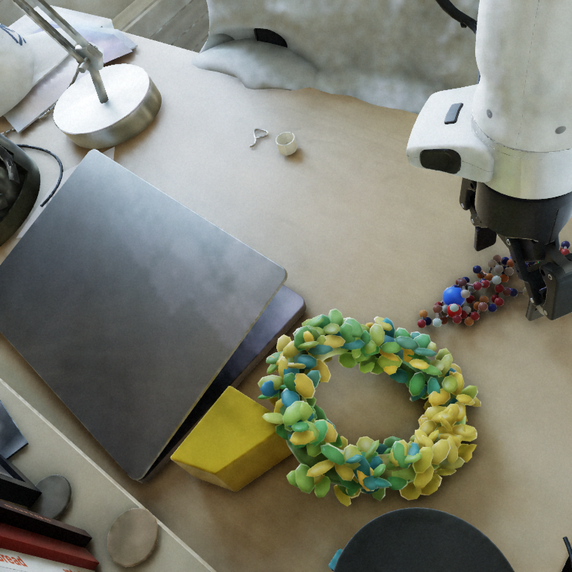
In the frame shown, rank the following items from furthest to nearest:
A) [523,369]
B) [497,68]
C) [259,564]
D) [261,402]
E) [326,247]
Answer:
[326,247], [261,402], [523,369], [259,564], [497,68]

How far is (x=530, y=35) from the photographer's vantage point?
287mm

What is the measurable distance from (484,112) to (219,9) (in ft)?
1.907

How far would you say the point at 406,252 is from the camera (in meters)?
0.610

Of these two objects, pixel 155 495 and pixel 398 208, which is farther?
pixel 398 208

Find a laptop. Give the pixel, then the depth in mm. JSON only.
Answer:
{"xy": [124, 280], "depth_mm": 609}

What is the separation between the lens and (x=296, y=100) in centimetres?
79.7

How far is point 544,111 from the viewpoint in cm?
32.3

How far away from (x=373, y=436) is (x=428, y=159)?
0.831ft

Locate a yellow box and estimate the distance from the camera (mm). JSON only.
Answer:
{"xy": [219, 439], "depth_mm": 471}

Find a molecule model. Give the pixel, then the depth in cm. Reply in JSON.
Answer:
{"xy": [458, 296], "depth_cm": 54.1}

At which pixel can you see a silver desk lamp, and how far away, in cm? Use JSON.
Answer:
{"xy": [106, 97], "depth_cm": 83.6}

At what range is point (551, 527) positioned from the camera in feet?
1.431

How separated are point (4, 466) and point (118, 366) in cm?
14.3

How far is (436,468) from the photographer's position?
476mm

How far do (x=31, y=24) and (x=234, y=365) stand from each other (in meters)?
0.926

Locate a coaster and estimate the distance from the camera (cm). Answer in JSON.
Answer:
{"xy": [142, 532], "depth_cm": 48.2}

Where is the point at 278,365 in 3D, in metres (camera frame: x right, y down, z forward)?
(-0.007, 0.071, 0.490)

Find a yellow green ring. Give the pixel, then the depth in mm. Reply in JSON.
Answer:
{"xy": [302, 421], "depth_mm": 448}

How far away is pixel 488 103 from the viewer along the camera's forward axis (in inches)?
13.74

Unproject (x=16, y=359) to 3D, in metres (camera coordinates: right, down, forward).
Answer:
(-0.318, 0.086, 0.648)

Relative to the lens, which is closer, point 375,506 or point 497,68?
point 497,68

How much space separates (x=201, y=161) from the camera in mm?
768
